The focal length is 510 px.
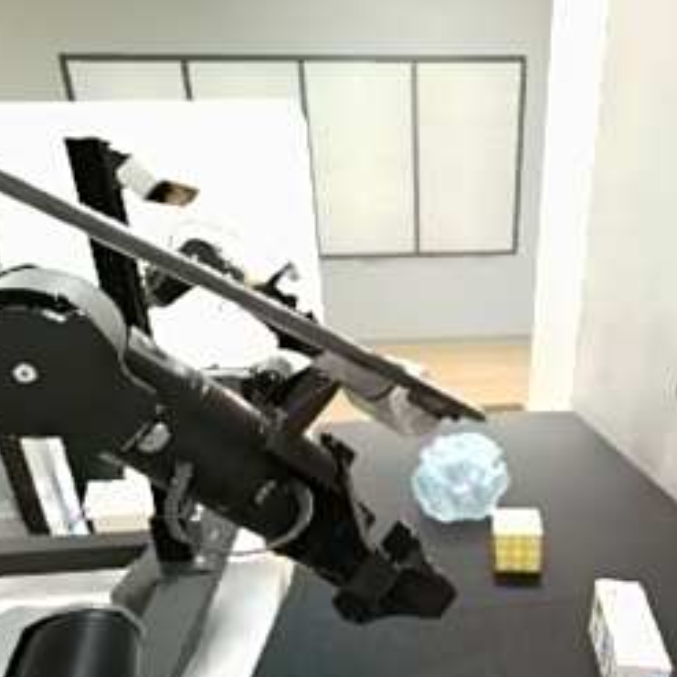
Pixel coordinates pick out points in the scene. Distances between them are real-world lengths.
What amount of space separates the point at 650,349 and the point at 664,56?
1.482 ft

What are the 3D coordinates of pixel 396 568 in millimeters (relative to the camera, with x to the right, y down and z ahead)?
(29, 111, 220)

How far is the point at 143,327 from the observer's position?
55.1 cm

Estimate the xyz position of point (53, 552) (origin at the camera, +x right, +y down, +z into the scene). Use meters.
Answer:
(-0.365, 0.296, 0.695)

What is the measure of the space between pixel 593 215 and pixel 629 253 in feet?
0.614

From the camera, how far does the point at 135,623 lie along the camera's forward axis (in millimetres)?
311

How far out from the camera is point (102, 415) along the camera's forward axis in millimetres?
221

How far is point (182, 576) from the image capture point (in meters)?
0.567

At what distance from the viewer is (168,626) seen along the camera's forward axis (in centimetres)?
49.0

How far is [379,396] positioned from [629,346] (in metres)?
0.827

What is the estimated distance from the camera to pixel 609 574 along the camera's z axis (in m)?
0.531

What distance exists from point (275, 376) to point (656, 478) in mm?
654

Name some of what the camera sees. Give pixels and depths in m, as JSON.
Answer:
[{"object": "white milk carton", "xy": [629, 648], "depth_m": 0.351}, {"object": "light blue bath puff", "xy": [475, 489], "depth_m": 0.648}, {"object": "puzzle cube", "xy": [516, 549], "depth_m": 0.552}]

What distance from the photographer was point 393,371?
0.370ft

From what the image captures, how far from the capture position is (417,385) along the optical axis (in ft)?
0.384
